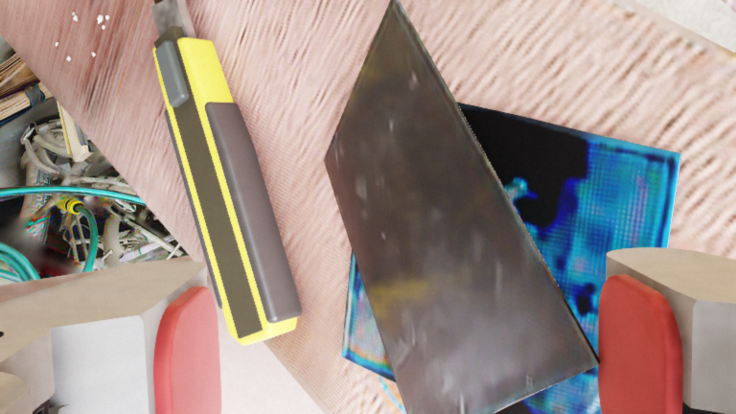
I wonder if pixel (399, 187) is further away from the camera than pixel (731, 399). (Y/N)
=> Y
I wonder if the thin dark rectangular plate seen at (465, 300) is further away from the camera than pixel (249, 213). (Y/N)
=> N
I wonder if pixel (122, 401) is further away from the camera than pixel (189, 92). (Y/N)
=> N
I wonder if pixel (214, 312) is further away from the camera than pixel (594, 143). (Y/N)
=> N
How far apart are the thin dark rectangular plate seen at (465, 300) and pixel (594, 143) in real space, point to point?
=> ~5.3 cm
